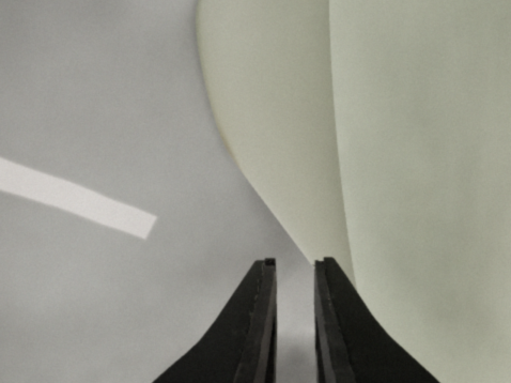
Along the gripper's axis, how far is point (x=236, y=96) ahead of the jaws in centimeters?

20.4 centimeters.

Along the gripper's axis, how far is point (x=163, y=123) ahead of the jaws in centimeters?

32.7 centimeters.

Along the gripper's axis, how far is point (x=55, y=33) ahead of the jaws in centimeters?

31.2 centimeters.

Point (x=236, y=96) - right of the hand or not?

No.

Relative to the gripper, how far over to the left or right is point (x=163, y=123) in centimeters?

Left 14.7 centimeters.

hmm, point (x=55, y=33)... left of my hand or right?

Left.

